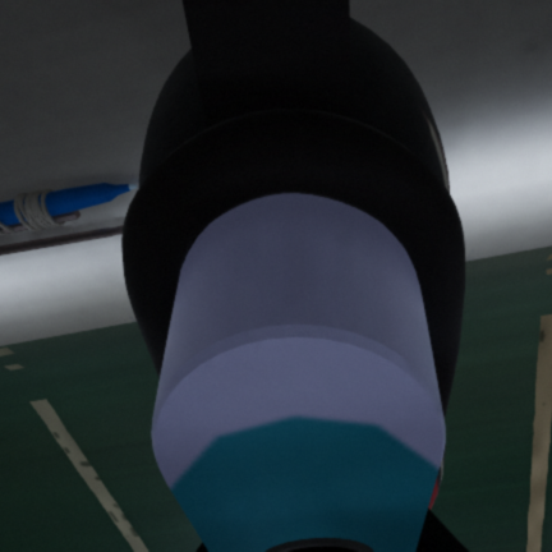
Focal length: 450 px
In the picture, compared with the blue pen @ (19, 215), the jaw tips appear lower.
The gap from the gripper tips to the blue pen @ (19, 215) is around 0.161 metres.
